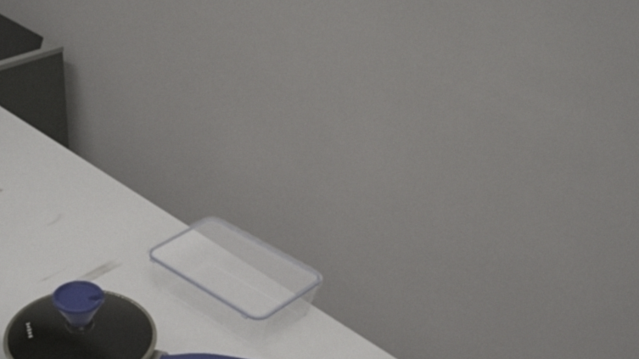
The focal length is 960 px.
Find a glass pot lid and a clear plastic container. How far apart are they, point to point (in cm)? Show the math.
Glass pot lid: at (52, 353), depth ≈ 101.5 cm
Clear plastic container: at (193, 255), depth ≈ 122.5 cm
Gap across the image ≈ 18.3 cm
Depth gap = 122.5 − 101.5 = 21.0 cm
Distance = √(gap across the image² + depth gap²) = √(18.3² + 21.0²) = 27.9 cm
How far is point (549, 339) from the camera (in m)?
1.567
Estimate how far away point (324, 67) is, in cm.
171.7
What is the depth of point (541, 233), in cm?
150.0
